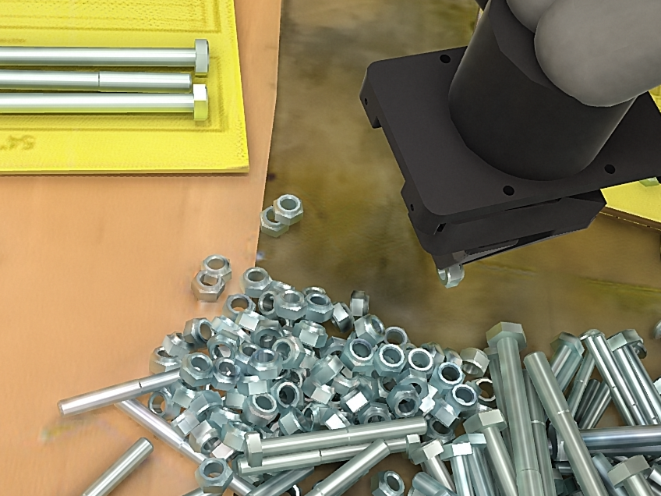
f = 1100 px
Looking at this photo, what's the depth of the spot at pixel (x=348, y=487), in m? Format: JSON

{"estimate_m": 0.445}

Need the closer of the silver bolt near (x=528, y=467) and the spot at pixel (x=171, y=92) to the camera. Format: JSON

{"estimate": "silver bolt near (x=528, y=467)"}

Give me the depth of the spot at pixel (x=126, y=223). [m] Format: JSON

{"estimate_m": 0.500}

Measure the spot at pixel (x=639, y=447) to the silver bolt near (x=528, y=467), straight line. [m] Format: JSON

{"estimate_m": 0.061}

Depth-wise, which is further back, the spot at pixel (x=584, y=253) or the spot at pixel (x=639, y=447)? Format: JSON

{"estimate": "spot at pixel (x=584, y=253)"}

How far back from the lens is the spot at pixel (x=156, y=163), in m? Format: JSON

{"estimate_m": 0.512}

